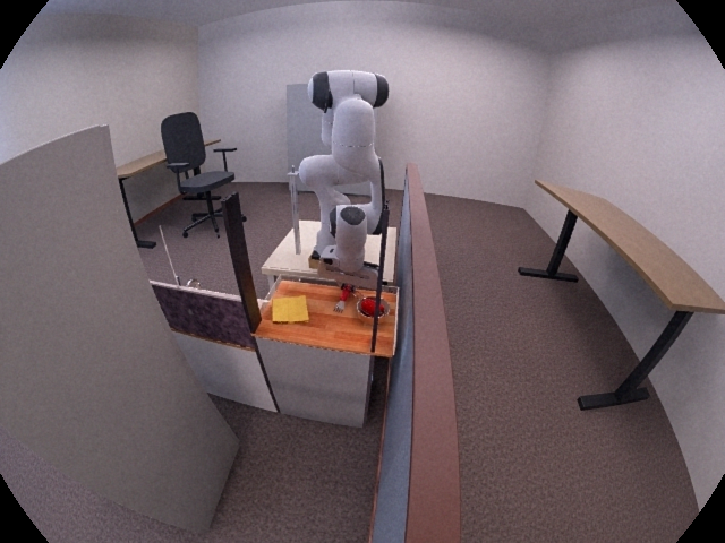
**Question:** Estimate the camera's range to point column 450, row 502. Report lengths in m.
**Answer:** It's about 0.261 metres away.

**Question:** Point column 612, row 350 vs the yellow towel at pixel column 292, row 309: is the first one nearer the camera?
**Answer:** no

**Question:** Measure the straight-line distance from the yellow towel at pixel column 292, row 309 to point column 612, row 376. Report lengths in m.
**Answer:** approx 1.768 metres

